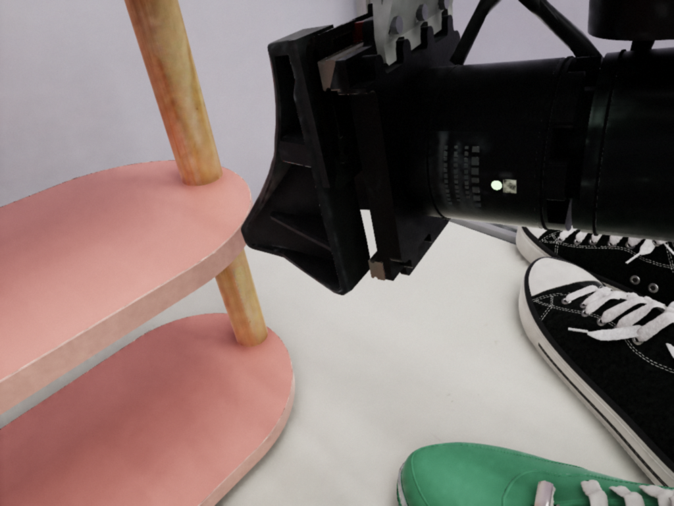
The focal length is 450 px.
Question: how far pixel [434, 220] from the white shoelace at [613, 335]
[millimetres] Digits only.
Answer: 237

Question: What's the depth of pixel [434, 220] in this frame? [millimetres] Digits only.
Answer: 195

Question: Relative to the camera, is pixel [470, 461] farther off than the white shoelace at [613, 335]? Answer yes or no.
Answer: no

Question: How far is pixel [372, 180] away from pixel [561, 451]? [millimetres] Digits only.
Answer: 294

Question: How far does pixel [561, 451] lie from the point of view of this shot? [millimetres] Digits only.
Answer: 339

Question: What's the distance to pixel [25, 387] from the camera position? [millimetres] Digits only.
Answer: 195

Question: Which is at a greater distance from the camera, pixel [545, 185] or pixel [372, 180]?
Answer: pixel [372, 180]

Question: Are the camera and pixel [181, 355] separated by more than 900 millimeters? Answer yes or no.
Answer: no

